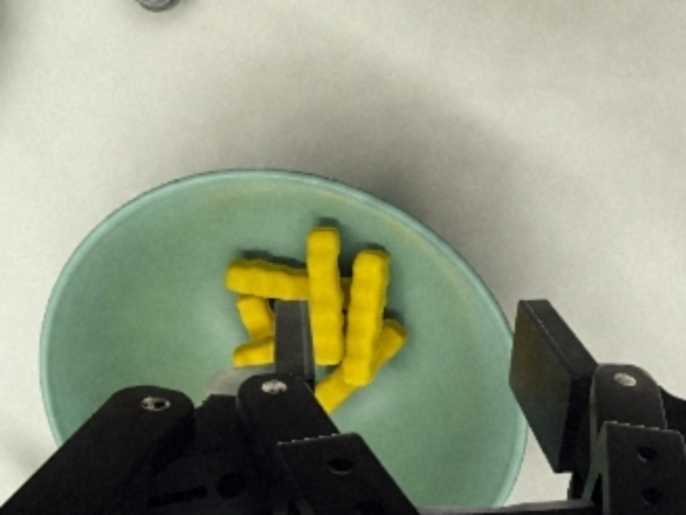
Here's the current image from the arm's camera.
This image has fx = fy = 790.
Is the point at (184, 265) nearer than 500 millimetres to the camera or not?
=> Yes
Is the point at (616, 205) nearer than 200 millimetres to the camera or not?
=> No
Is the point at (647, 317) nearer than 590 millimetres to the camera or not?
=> Yes
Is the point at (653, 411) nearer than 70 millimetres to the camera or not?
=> No
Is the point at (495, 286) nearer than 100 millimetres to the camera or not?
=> No
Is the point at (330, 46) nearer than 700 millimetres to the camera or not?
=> Yes
